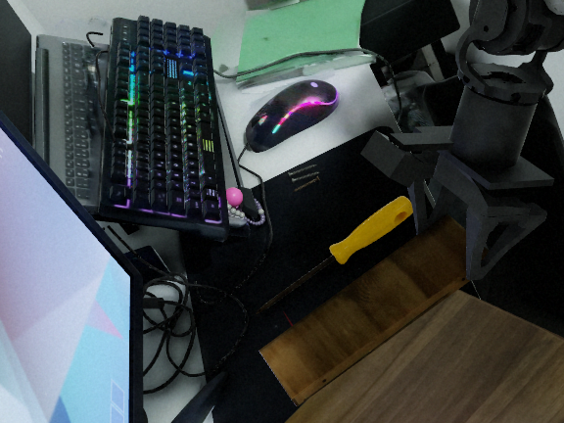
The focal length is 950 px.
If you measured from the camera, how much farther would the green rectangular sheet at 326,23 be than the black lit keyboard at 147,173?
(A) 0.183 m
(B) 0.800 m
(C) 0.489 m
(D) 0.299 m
(D)
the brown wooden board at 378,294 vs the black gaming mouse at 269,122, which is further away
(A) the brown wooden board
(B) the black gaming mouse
(B)
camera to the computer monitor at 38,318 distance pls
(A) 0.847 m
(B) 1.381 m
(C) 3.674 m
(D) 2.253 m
(A)
